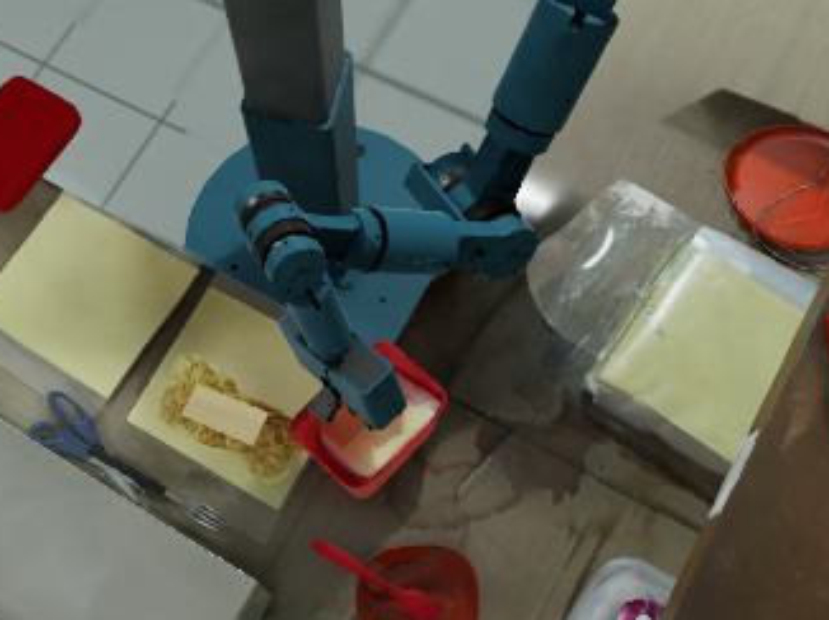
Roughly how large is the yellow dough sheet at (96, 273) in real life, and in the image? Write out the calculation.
Physical span ≈ 20.8 cm
Edge pixels: (42, 355), (127, 228)
Span in pixels = √((127 − 42)² + (355 − 228)²) = 153 px
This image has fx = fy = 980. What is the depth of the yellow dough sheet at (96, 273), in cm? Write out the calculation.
Depth = focal length × physical span / span in pixels = 980 × 20.8 / 153 = 133.2 cm
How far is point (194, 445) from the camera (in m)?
1.248
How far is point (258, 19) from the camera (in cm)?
123.0
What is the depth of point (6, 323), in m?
1.319
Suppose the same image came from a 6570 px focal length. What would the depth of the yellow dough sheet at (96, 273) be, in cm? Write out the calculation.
Depth = focal length × physical span / span in pixels = 6570 × 20.8 / 153 = 893.2 cm
